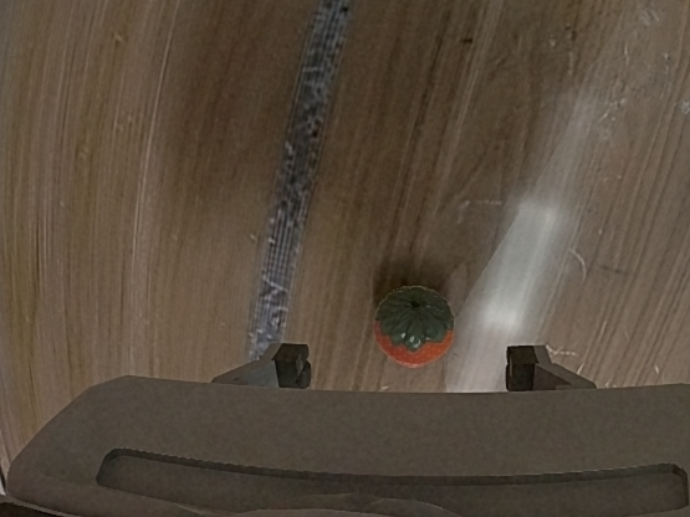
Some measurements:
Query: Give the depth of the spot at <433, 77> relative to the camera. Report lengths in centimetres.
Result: 24.6 cm
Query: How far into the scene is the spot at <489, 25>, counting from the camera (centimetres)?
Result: 23.2 cm
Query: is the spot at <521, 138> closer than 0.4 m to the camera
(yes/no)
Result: yes
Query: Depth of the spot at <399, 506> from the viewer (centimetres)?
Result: 8.2 cm
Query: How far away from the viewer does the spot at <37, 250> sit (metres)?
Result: 0.327 m
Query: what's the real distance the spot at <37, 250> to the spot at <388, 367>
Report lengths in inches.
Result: 10.4 in
